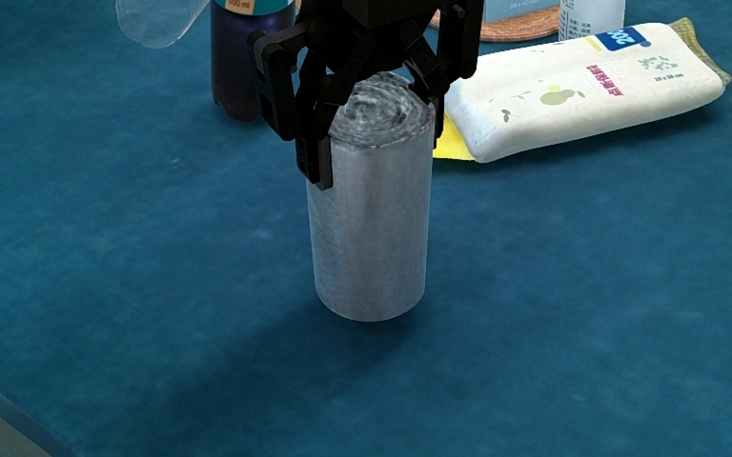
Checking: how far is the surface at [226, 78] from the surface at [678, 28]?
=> around 348 mm
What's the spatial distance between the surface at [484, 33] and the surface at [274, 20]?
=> around 223 mm
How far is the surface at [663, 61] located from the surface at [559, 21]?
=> around 142 mm
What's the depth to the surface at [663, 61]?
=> around 1117 mm
